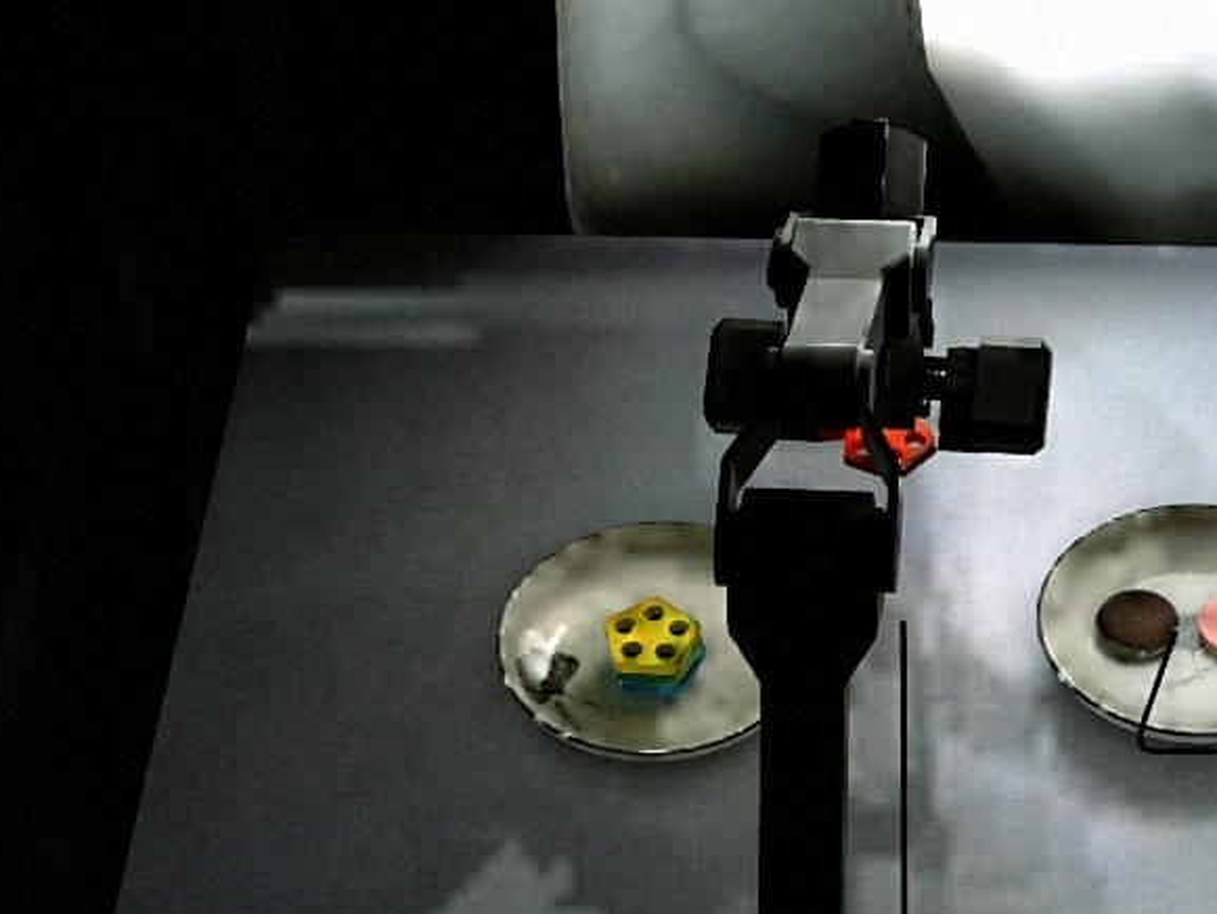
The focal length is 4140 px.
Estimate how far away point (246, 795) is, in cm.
227.5
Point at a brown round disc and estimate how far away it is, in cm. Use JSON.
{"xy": [1140, 611], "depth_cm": 231.4}
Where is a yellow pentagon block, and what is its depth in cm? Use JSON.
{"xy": [658, 636], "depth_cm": 229.8}
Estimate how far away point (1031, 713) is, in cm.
228.6
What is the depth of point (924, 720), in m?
2.287
